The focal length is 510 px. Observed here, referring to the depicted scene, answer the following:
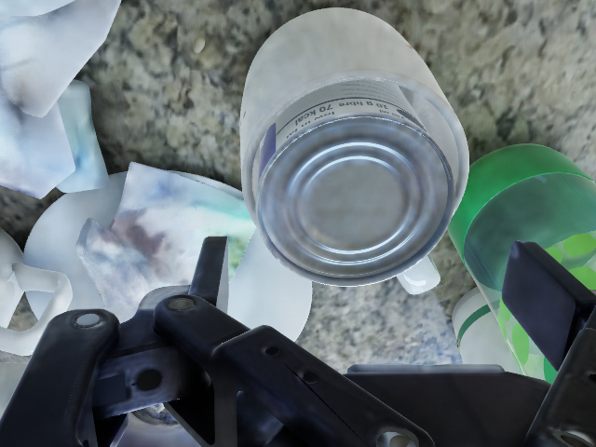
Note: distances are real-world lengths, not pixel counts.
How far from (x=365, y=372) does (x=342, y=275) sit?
0.383 ft

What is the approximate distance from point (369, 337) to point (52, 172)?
258 mm

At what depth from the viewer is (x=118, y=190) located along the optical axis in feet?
1.001

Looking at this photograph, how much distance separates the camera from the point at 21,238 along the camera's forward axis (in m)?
0.333

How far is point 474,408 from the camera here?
8.8cm

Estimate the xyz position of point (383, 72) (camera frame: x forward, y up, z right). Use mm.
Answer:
(176, 52, 29)

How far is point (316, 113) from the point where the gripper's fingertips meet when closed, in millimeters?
50

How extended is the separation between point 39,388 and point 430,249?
0.501 ft

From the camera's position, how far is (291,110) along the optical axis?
0.198 metres

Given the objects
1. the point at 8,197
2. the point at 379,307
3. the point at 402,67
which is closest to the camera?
the point at 402,67

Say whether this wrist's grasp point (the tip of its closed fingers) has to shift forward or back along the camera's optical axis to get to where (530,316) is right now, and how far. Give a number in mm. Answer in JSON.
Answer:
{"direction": "back", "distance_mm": 26}

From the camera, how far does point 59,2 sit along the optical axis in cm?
14.7

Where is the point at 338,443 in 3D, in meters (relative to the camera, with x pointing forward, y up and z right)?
(0.072, -0.031, 0.006)

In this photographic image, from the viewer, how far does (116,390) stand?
4.14 inches

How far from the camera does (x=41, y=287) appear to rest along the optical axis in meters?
0.319

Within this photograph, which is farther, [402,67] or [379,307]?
[379,307]

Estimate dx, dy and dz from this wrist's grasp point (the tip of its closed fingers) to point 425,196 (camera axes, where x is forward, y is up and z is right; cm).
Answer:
(2.1, 1.8, 2.6)

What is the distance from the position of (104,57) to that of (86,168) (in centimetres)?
6.0

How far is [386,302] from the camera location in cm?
37.6

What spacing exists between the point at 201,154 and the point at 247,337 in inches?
8.92

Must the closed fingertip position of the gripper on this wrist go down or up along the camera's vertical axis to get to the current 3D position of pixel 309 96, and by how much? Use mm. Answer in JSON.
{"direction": "up", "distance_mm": 57}

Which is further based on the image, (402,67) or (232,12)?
(232,12)

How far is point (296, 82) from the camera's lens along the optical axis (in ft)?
0.597

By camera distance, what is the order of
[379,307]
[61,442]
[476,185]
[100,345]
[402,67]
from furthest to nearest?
[379,307]
[476,185]
[402,67]
[100,345]
[61,442]

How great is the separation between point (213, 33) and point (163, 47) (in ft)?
0.092

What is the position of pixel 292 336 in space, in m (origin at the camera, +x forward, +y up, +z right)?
(0.376, -0.083, -0.004)
